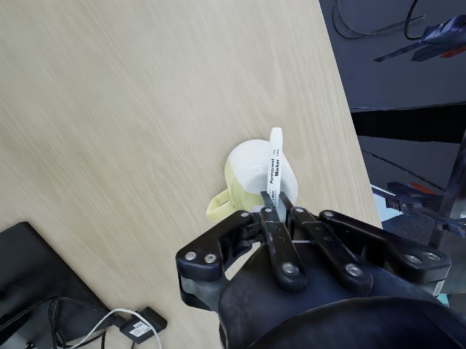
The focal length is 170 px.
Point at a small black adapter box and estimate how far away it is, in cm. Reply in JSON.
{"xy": [142, 332], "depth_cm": 37.1}
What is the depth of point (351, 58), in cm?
88.7
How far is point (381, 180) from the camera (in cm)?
106.9
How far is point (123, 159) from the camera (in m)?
0.280
